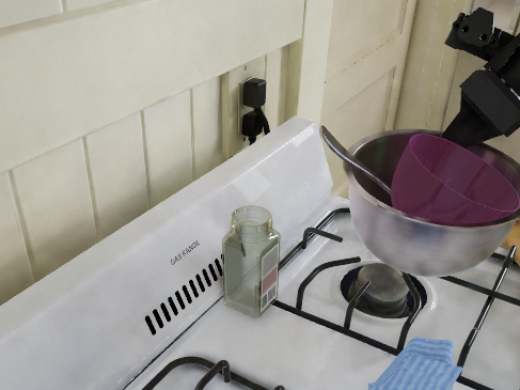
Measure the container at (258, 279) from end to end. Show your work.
True span ≈ 11.5 cm
Edges: (247, 316), (253, 205)
Span in pixels = √((253 - 247)² + (316 - 205)²) = 111 px
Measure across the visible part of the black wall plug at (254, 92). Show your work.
True span ≈ 3.9 cm
Edges: (253, 109), (255, 78)
Span in pixels = √((255 - 253)² + (109 - 78)²) = 31 px
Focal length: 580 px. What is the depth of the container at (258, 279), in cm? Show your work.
Depth = focal length × true span / span in pixels = 580 × 11.5 / 111 = 60.1 cm
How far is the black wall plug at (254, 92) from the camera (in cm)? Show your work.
Depth = focal length × true span / span in pixels = 580 × 3.9 / 31 = 73.0 cm
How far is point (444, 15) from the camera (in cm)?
158.4
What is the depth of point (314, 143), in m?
0.771
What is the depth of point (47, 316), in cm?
45.2
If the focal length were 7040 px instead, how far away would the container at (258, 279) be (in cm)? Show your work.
Depth = focal length × true span / span in pixels = 7040 × 11.5 / 111 = 729.4 cm
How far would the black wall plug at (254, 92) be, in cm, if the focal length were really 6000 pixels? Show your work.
Depth = focal length × true span / span in pixels = 6000 × 3.9 / 31 = 754.8 cm
